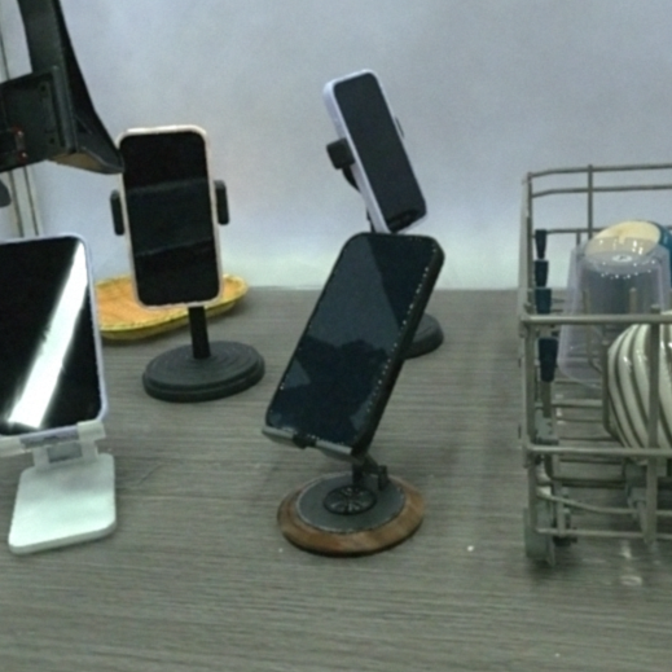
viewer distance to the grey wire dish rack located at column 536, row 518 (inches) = 19
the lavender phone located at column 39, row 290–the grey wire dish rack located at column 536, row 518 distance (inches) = 14
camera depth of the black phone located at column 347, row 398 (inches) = 20
